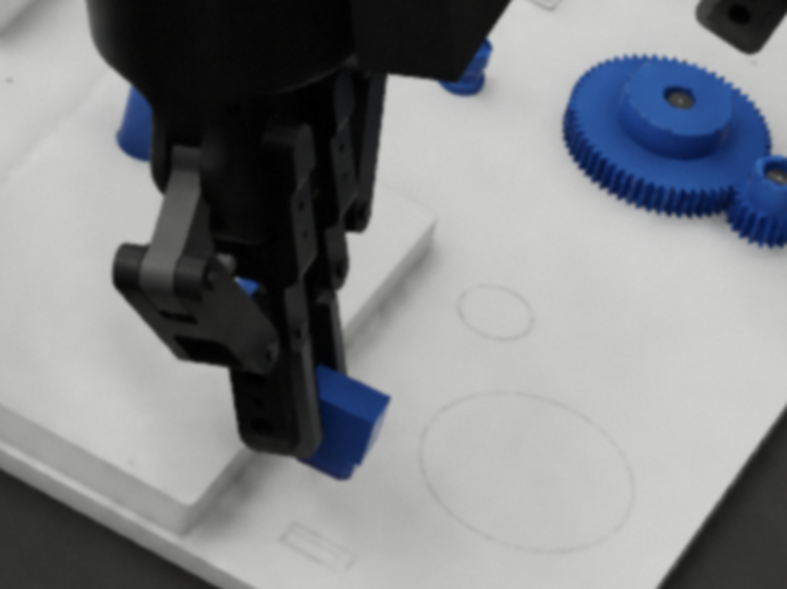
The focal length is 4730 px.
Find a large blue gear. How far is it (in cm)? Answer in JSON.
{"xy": [632, 152], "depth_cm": 140.4}
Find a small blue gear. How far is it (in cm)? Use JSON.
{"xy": [751, 206], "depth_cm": 139.7}
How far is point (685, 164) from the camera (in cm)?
140.5
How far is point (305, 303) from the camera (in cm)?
121.6
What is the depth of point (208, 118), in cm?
115.3
